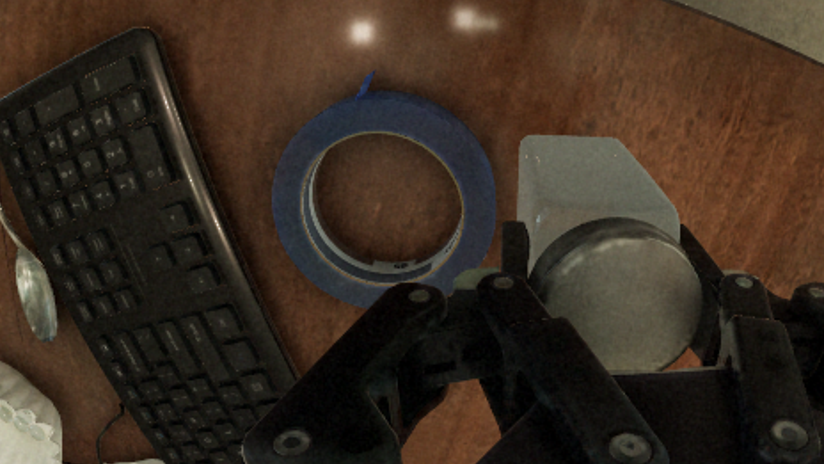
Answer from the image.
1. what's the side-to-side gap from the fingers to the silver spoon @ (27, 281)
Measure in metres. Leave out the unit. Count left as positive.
0.357
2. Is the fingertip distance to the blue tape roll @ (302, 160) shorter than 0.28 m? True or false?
True.
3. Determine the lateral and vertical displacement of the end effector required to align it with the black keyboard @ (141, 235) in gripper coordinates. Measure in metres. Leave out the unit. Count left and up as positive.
[0.229, -0.041]
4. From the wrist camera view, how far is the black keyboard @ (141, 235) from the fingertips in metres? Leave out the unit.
0.250
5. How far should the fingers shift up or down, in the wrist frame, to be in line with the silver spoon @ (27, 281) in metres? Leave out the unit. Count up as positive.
-0.084
